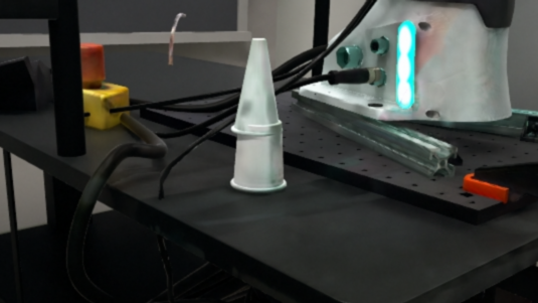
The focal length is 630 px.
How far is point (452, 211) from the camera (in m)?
0.46
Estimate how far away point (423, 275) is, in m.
0.36
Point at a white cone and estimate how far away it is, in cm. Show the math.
Location: (257, 84)
Edges: (253, 136), (262, 38)
Size in the image = sqrt((262 - 253)**2 + (136 - 38)**2) = 98 px
Physical size ~ 7.4 cm
Depth = focal length * physical size / size in the image = 630 * 7.4 / 98 = 47.6 cm
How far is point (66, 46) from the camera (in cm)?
55.1
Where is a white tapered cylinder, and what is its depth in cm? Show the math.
Location: (256, 159)
Edges: (253, 124), (259, 193)
Size in the image = sqrt((259 - 253)**2 + (193 - 124)**2) = 69 px
Physical size ~ 5.3 cm
Depth = focal length * physical size / size in the image = 630 * 5.3 / 69 = 48.4 cm
